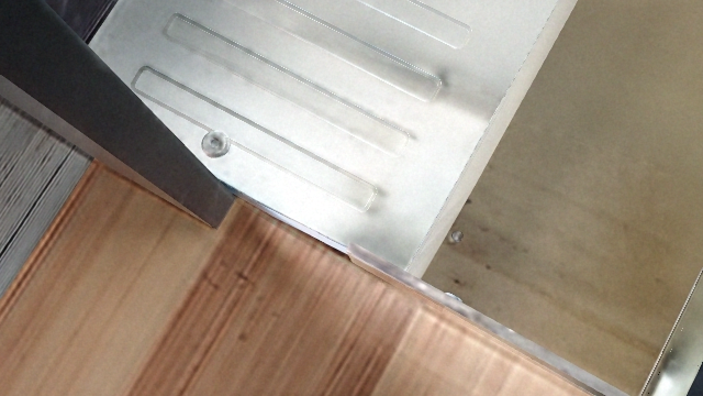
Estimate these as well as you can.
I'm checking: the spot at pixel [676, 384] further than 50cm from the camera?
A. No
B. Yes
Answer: A
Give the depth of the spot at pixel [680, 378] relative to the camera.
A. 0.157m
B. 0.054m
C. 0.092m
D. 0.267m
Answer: D
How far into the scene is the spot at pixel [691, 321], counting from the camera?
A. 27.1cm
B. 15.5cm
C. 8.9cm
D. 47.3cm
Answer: A
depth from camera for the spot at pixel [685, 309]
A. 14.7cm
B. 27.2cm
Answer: B
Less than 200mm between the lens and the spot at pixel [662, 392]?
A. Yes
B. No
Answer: B
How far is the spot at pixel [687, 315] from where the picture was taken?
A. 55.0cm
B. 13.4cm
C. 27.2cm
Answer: C
